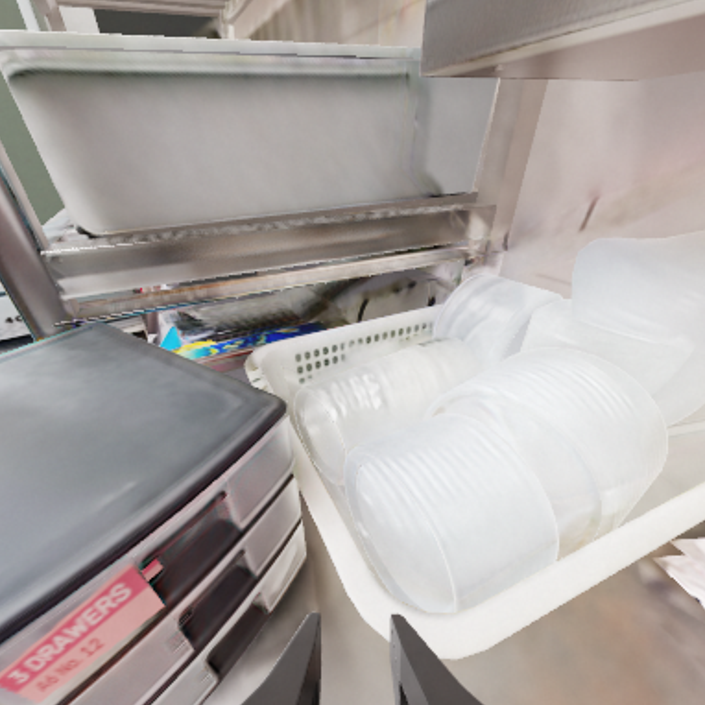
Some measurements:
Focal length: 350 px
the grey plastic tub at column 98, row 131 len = 42.3 centimetres
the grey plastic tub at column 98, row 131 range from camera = 26.4 centimetres
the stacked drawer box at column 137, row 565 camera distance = 13.9 centimetres
